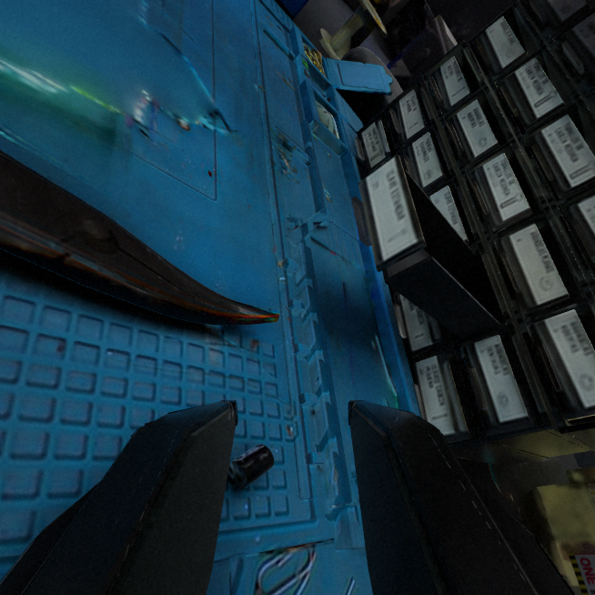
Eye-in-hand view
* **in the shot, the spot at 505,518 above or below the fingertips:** below
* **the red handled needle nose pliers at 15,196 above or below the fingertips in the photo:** above
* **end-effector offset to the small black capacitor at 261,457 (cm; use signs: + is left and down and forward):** (1.0, 2.9, 2.1)
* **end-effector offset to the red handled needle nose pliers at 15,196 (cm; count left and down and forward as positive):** (6.3, -4.5, 1.9)
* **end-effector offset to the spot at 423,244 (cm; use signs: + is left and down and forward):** (-4.5, -2.9, 6.1)
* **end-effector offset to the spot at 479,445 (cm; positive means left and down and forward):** (-8.9, 6.9, 8.0)
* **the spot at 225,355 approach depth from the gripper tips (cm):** 4.8
